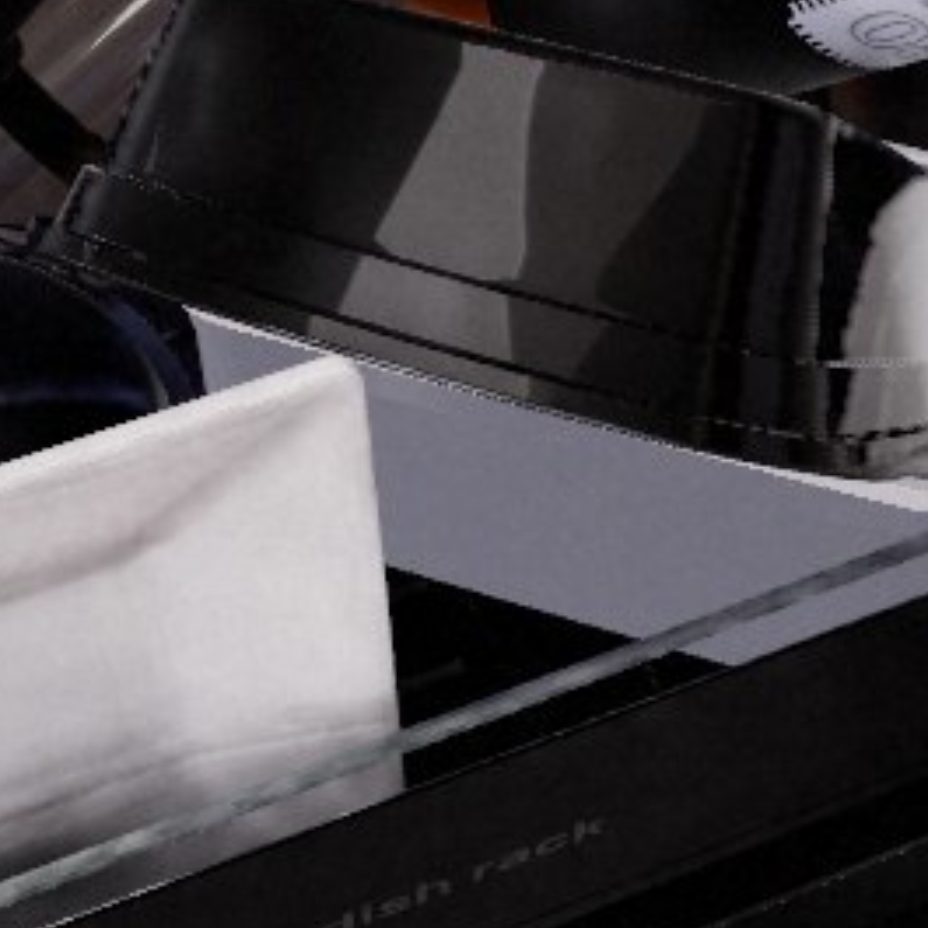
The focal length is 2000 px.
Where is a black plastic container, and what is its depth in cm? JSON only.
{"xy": [351, 134], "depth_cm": 29.5}
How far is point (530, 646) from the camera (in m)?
0.51
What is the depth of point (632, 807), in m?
0.38
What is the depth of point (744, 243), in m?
0.28
